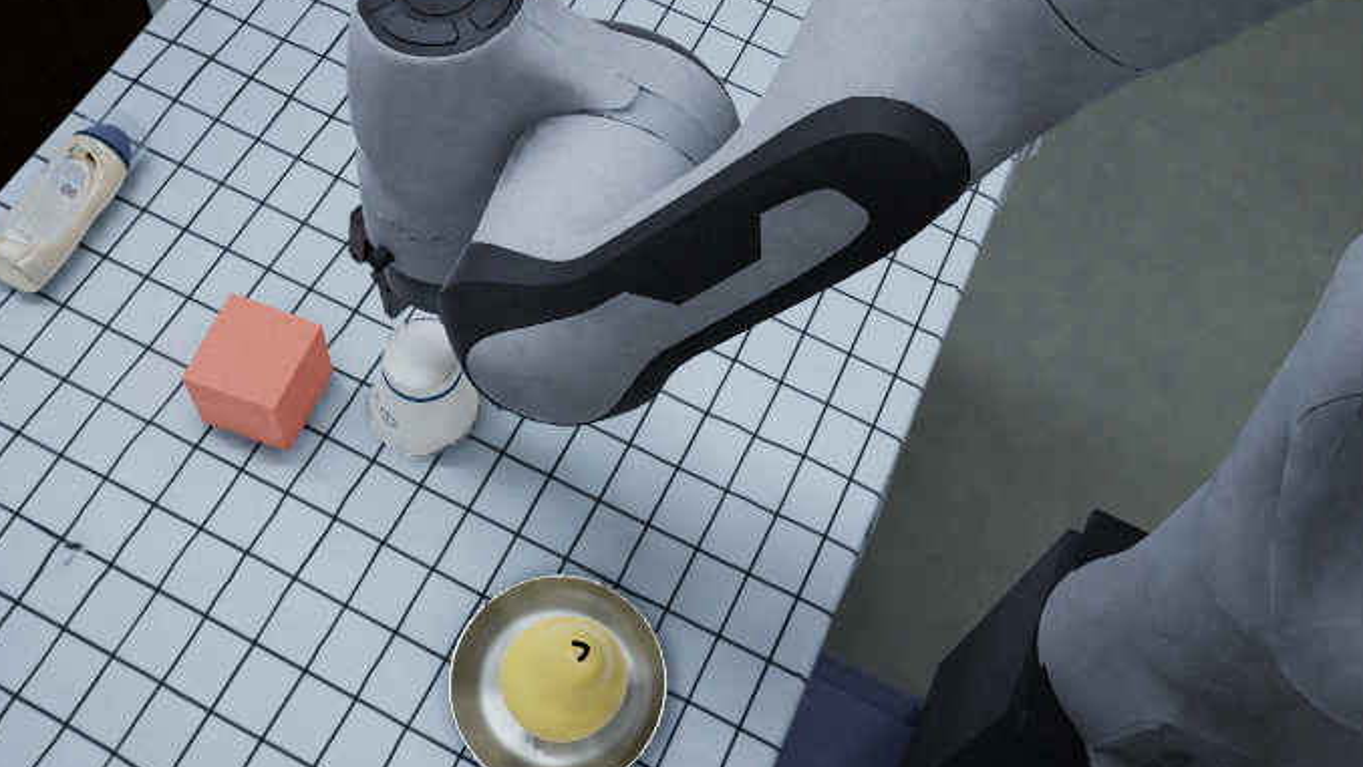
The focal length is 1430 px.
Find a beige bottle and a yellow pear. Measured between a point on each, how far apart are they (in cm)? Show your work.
Beige bottle: pixel (93, 170), depth ≈ 101.5 cm
Yellow pear: pixel (582, 683), depth ≈ 82.5 cm
Difference in the image plane ≈ 47.2 cm
Depth difference = 101.5 - 82.5 = 19.0 cm
Total distance = √(difference in the image plane² + depth difference²) = √(47.2² + 19.0²) = 50.9 cm
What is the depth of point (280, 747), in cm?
86.8
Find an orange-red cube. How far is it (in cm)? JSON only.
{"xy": [288, 361], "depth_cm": 92.3}
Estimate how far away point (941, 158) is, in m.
0.459
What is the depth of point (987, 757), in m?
1.003
